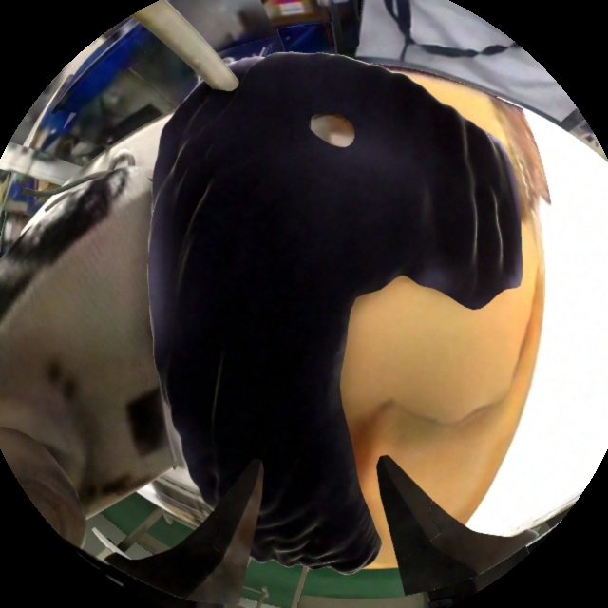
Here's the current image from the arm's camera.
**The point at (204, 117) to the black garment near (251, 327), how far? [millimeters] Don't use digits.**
One hundred forty-six millimetres

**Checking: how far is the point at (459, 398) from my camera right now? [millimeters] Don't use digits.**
One hundred twenty-seven millimetres

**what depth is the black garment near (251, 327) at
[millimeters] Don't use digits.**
One hundred eighteen millimetres

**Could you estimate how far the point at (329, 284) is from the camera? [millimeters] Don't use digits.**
One hundred fourteen millimetres

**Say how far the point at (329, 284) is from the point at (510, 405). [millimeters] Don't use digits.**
One hundred seventy-six millimetres

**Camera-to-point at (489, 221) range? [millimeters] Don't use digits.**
One hundred nine millimetres

